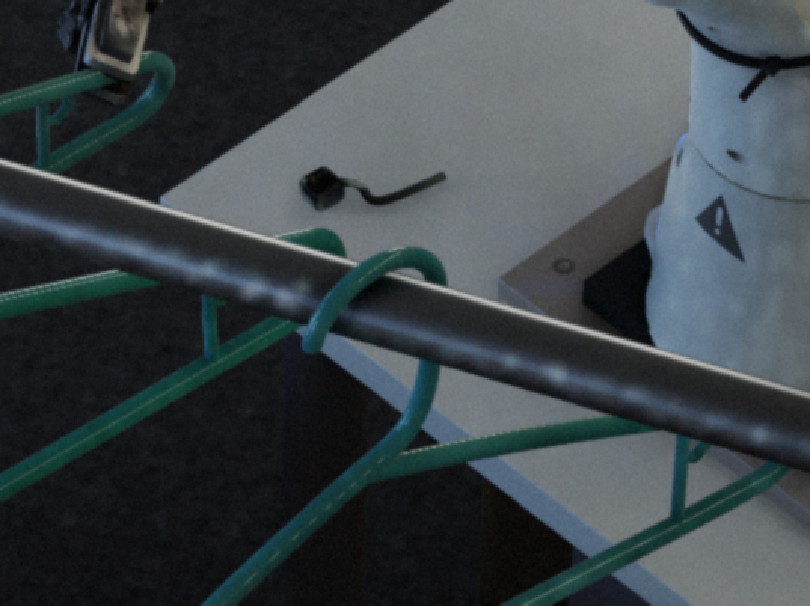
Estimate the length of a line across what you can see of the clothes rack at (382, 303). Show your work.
Real span ≈ 2.5 cm
Edges: (604, 413), (626, 339)
Span in pixels = sqrt((626 - 604)^2 + (413 - 339)^2) = 77 px
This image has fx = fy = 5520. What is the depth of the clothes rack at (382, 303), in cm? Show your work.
Distance = focal length * real span / span in pixels = 5520 * 2.5 / 77 = 179.2 cm
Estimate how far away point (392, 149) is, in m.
3.05
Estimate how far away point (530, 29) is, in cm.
311.6
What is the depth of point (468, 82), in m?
3.09
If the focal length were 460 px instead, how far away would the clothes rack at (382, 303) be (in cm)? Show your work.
Distance = focal length * real span / span in pixels = 460 * 2.5 / 77 = 14.9 cm
